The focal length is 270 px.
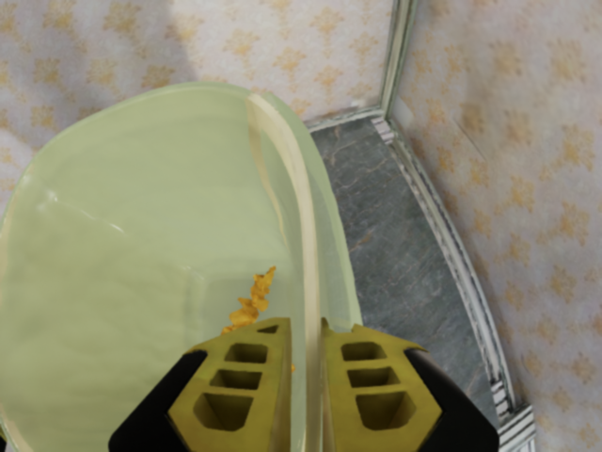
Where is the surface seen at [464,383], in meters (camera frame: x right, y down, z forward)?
(0.280, 0.270, 0.347)

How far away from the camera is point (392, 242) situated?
0.442 m

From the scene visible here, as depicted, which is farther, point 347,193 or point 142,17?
point 347,193

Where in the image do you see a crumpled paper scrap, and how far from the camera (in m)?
[246,311], 0.345 m

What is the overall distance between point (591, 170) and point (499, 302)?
32.1cm

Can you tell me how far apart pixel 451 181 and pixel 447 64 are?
222mm

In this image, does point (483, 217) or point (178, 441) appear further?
point (483, 217)

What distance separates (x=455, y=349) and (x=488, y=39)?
47.3 cm

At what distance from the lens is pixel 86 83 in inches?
10.88

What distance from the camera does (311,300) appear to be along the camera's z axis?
78 mm

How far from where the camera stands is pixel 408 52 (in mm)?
407

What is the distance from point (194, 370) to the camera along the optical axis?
0.051 meters

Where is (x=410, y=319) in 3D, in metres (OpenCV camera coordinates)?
(0.179, 0.153, 0.397)

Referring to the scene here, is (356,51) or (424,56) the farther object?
(356,51)

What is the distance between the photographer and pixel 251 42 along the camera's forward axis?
1.133 ft

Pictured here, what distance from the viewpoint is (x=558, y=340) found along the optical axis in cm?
24.9

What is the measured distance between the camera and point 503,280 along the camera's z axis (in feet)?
1.237

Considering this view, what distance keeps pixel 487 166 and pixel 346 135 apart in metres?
0.282
